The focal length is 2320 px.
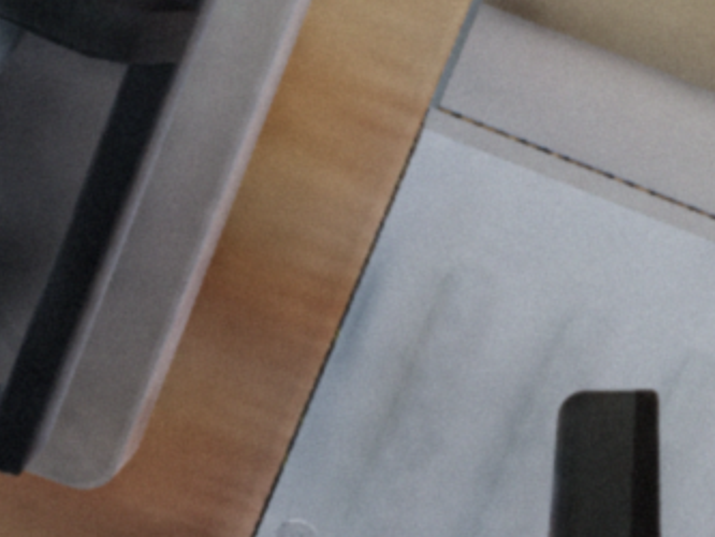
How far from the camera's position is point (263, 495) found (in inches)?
13.83

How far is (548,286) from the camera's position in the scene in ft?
1.10

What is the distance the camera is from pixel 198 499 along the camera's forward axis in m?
0.35

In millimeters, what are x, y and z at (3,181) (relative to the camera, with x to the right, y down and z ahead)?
(-48, -12, 325)

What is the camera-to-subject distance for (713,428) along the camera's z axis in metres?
0.34

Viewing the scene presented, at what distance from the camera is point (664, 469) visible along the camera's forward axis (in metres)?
0.35

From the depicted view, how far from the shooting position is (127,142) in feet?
1.02

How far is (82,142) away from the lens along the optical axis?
1.056 ft

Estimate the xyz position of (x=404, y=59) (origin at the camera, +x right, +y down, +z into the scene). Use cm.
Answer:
(0.7, -2.9, 32.7)

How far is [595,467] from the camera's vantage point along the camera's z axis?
5.82 inches

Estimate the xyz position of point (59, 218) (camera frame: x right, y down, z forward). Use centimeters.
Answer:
(-4.1, -0.7, 32.6)

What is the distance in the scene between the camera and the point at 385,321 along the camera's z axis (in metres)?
0.34
